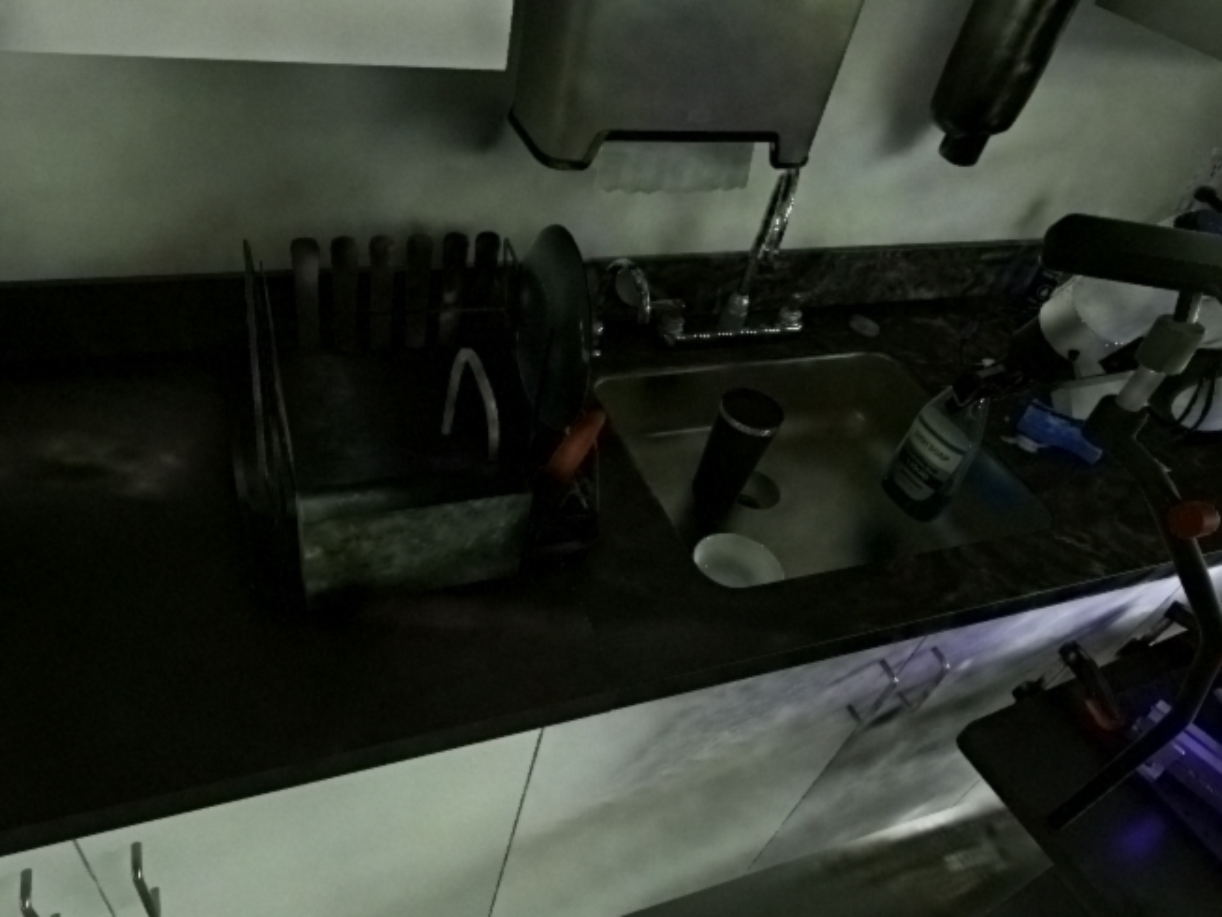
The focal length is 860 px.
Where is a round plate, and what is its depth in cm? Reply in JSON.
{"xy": [552, 253], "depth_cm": 84.1}
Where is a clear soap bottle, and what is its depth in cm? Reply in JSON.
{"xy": [944, 438], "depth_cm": 114.7}
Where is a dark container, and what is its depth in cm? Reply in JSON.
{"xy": [734, 455], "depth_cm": 117.5}
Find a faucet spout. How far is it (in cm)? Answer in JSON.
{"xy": [768, 242], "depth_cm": 105.9}
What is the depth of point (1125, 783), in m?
0.981
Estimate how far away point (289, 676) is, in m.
0.784
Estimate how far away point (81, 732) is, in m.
0.717
